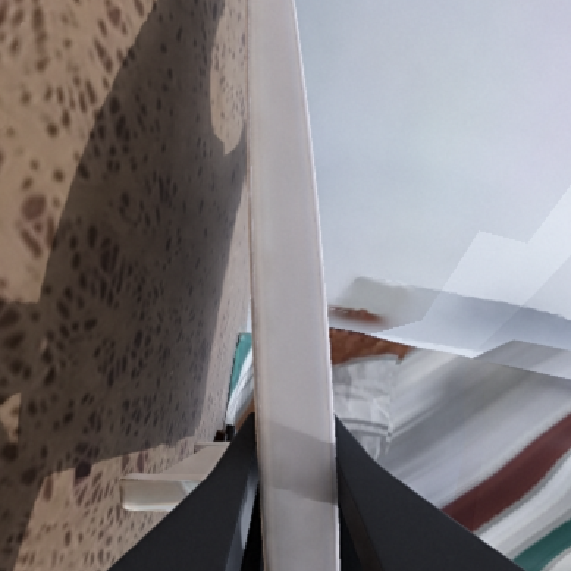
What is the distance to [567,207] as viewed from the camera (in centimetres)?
38.4

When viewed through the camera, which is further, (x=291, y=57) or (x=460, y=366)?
(x=460, y=366)

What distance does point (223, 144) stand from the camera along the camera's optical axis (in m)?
0.246

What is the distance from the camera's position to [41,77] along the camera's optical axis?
0.077m

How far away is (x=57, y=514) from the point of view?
0.102 metres

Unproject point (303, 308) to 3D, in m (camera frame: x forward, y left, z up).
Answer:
(0.082, -0.004, -0.005)

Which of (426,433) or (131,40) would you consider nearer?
(131,40)

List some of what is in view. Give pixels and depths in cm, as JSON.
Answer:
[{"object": "white extension table", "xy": [281, 102], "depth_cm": 9.6}]

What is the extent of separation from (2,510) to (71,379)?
0.047m

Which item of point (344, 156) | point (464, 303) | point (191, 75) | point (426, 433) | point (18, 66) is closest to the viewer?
point (18, 66)

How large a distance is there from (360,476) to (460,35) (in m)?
0.339

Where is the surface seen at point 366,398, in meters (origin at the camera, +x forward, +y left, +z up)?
(0.484, -0.102, -0.140)

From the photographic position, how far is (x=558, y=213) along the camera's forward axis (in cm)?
39.5

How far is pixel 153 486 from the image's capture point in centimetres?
11.0

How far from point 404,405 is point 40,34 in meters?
0.504

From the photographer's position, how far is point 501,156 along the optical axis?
0.358 m

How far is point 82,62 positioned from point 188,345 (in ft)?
0.580

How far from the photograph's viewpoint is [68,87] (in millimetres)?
88
